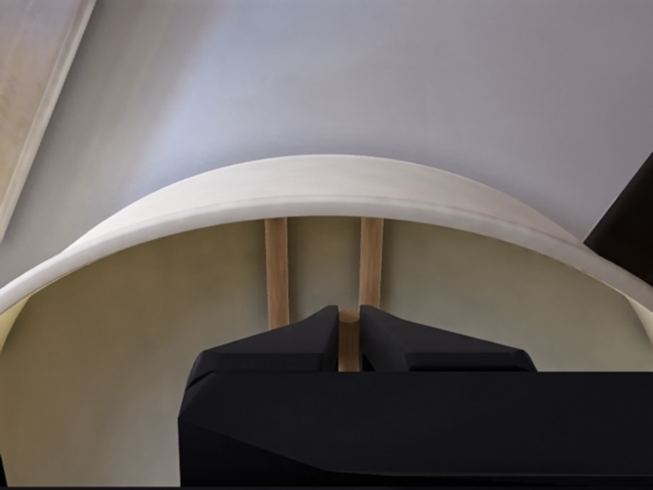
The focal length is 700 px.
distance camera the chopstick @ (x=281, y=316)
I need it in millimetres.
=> ~237 mm.
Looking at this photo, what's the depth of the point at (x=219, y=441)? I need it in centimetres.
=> ~8.9 cm.
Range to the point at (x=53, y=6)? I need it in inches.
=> ~8.2 in.
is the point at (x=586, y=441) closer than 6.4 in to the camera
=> Yes.
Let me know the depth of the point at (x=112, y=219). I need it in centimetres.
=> ~20.9 cm.
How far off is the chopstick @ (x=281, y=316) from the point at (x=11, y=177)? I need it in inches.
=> ~4.0 in.
